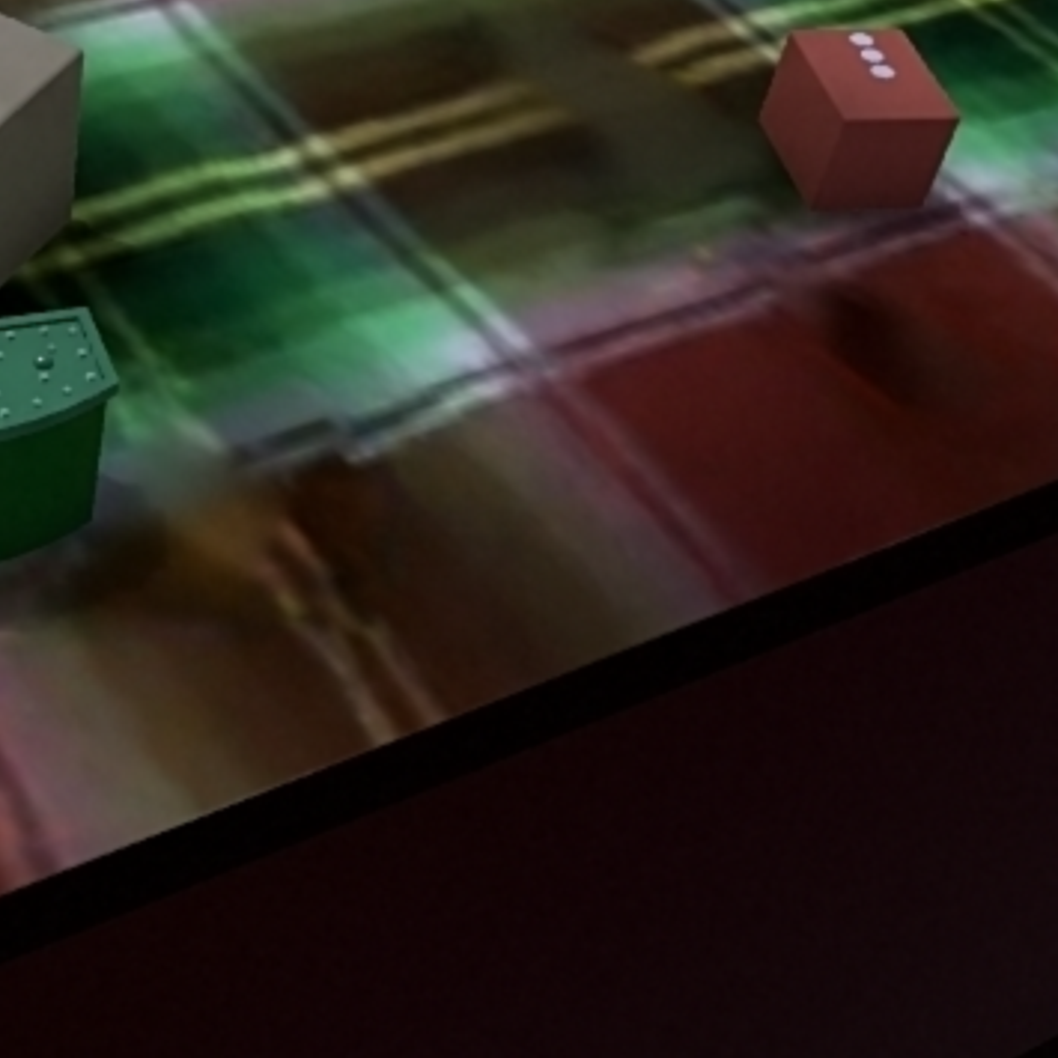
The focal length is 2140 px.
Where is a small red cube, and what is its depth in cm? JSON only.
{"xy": [889, 126], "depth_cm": 27.5}
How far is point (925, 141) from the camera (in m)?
0.28
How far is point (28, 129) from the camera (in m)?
0.24
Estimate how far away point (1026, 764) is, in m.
0.32
